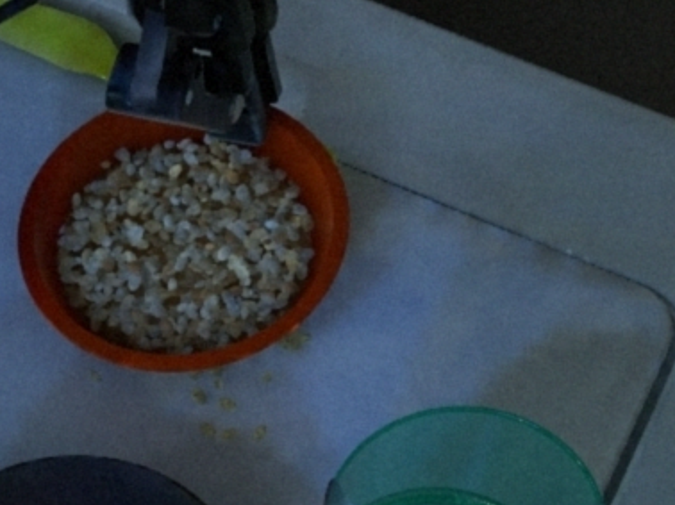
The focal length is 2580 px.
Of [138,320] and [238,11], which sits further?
[138,320]

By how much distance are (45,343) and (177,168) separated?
81mm

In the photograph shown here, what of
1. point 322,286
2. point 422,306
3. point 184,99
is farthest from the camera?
point 422,306

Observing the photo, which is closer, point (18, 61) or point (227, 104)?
point (227, 104)

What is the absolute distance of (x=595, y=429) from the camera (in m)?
0.94

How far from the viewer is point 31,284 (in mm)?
906

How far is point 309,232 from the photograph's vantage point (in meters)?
0.94

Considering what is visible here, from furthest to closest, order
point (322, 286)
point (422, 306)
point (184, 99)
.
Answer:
point (422, 306)
point (322, 286)
point (184, 99)

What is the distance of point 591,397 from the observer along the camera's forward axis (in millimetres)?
952

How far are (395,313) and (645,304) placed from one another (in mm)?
95

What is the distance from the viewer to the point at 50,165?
928mm

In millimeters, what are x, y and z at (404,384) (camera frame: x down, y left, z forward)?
(48, -25, 948)

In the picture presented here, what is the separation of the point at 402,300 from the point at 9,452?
0.16 meters

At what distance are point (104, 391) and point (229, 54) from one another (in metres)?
0.14

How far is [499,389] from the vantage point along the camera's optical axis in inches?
37.41

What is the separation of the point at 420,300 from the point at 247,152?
8.7 centimetres

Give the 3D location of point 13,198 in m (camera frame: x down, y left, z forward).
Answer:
(-0.020, 0.124, 0.982)

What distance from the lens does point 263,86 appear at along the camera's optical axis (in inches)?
36.87

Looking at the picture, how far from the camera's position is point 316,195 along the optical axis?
3.078 ft

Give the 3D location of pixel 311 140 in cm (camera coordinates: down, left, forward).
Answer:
(-4.1, 0.9, 93.6)

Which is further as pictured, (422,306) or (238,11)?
(422,306)

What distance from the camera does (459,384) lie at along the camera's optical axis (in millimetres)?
950

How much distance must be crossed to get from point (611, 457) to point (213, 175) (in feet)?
0.58
